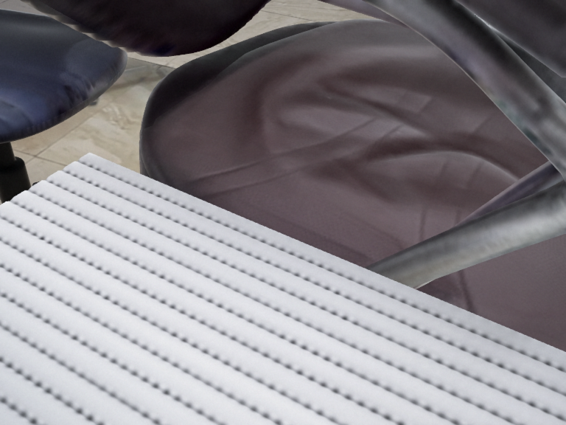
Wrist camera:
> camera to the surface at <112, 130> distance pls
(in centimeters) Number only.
174.9
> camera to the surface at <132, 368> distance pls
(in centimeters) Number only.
19.3
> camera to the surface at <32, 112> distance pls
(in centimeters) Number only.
83.5
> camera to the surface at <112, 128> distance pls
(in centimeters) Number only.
176.1
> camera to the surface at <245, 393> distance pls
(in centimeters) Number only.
18.7
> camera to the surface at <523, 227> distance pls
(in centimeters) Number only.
21.6
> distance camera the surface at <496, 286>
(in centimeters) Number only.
36.9
